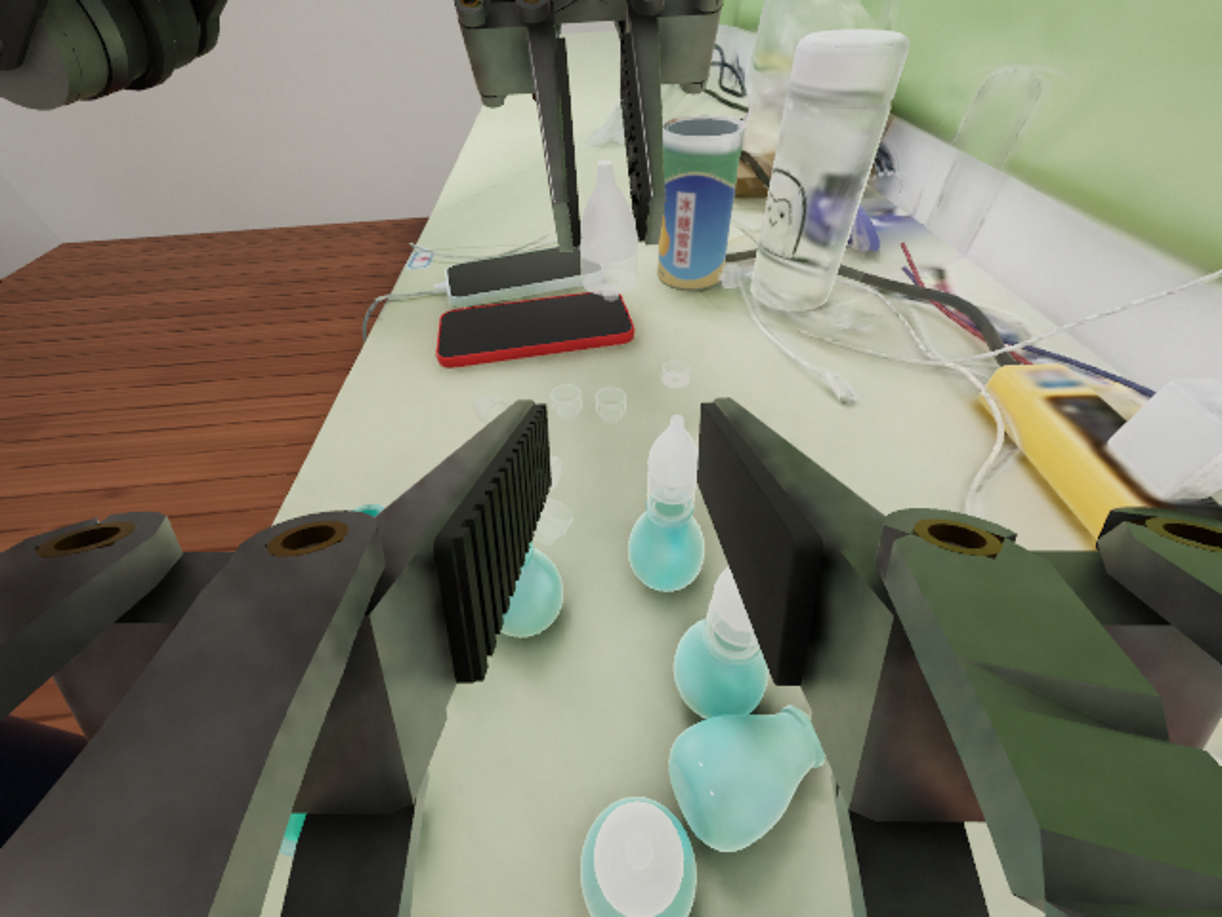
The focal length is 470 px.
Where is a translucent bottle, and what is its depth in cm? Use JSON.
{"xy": [823, 172], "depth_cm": 32.0}
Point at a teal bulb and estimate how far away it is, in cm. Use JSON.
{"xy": [676, 562], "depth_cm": 20.9}
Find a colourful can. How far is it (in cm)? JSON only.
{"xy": [692, 205], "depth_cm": 37.6}
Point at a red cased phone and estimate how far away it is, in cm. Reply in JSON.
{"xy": [533, 337], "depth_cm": 37.2}
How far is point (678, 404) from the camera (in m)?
0.326
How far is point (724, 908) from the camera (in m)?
0.155
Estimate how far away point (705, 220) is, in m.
0.384
